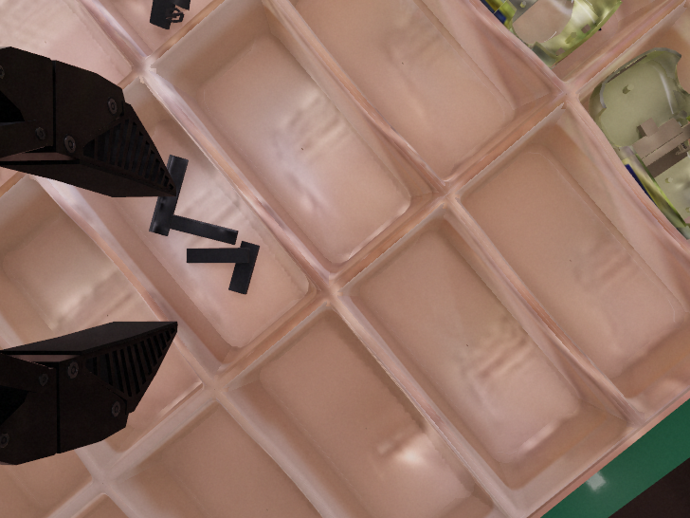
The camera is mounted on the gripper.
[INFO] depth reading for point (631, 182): 10 inches.
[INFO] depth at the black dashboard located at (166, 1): 11 inches.
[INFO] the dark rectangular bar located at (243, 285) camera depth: 11 inches.
